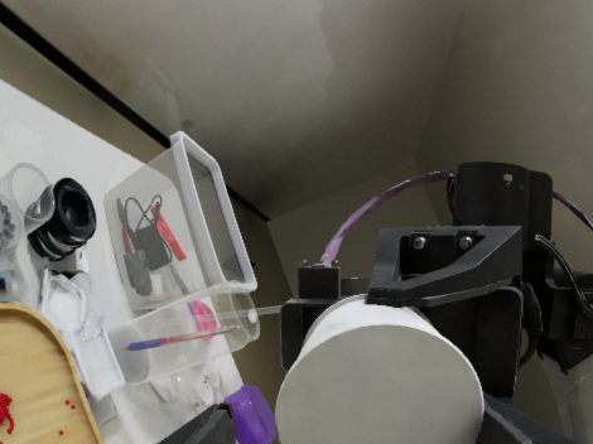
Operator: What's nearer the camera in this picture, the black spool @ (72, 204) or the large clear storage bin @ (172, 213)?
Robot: the black spool
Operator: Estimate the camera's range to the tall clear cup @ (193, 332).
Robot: 35.9 cm
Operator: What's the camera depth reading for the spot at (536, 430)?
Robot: 5.3 cm
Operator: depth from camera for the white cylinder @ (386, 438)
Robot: 7.2 cm
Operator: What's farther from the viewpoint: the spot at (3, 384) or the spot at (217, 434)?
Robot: the spot at (3, 384)
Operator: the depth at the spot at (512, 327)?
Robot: 13.9 cm
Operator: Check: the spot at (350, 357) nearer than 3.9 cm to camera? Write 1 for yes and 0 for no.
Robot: 0
